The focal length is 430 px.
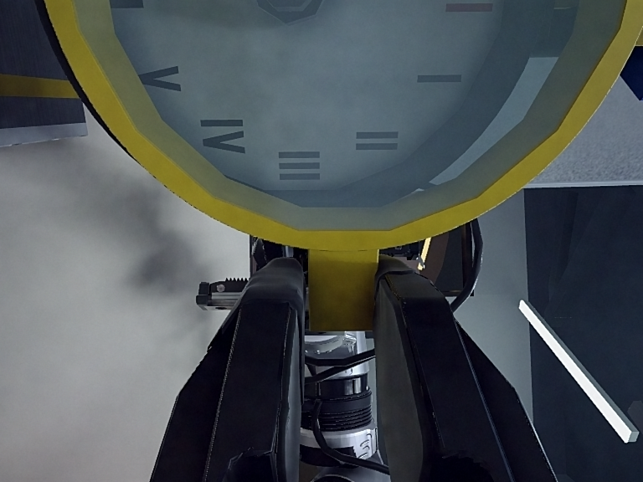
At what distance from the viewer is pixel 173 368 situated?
29.6 centimetres

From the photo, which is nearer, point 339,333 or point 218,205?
point 218,205

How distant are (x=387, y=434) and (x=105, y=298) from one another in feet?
0.566

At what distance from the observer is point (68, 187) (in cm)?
17.6

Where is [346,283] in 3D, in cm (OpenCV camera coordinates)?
(0.5, 0.9, 8.8)

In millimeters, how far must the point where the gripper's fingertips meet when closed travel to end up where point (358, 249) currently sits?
14

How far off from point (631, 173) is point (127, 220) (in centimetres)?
126.7

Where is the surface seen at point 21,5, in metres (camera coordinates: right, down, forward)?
(-0.092, -0.072, 0.133)

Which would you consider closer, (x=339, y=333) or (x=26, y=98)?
(x=26, y=98)

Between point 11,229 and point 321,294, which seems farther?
point 11,229

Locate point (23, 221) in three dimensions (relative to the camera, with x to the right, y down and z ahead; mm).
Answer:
(-103, -7, 149)

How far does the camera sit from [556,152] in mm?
77

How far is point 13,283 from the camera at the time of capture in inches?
5.66

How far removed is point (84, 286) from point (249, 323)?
156mm

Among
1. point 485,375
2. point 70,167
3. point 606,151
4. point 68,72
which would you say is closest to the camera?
point 485,375

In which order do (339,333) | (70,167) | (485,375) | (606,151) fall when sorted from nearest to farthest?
(485,375)
(70,167)
(339,333)
(606,151)

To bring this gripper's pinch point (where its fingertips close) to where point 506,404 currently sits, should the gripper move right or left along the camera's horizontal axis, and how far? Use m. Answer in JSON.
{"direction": "right", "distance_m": 0.021}

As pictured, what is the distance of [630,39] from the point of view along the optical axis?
0.070 m

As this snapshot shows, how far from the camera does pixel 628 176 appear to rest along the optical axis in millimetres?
1114

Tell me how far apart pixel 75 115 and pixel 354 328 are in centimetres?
13.7

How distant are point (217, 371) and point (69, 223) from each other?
146 millimetres

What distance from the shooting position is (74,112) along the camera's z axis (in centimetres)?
16.1

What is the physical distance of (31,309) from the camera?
6.00 inches

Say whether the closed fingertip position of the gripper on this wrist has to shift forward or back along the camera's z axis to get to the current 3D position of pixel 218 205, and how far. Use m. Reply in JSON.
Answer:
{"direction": "back", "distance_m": 0.017}

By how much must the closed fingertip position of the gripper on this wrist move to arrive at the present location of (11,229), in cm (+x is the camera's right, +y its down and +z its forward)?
(-10.6, -1.0, 4.5)

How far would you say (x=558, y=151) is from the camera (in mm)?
77

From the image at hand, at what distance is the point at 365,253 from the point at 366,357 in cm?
18.6
